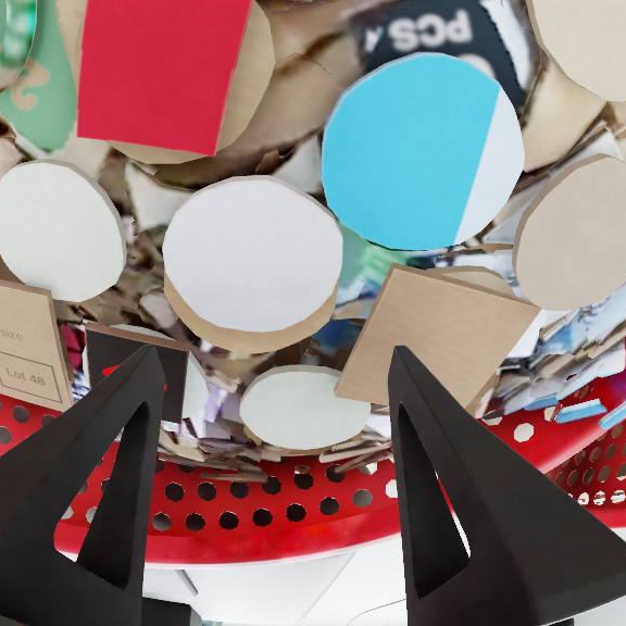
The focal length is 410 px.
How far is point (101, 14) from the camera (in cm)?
7.5
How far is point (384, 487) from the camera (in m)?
0.212
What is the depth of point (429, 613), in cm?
6.8
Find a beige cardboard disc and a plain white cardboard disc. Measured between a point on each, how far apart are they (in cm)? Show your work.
Beige cardboard disc: at (592, 236), depth ≈ 10.5 cm
Plain white cardboard disc: at (248, 226), depth ≈ 11.3 cm
Gap in the image plane ≈ 10.5 cm
Depth gap = 11.3 − 10.5 = 0.8 cm
Straight-line distance = √(gap in the image plane² + depth gap²) = √(10.5² + 0.8²) = 10.5 cm
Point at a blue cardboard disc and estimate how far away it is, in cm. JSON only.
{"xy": [391, 161], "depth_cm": 9.9}
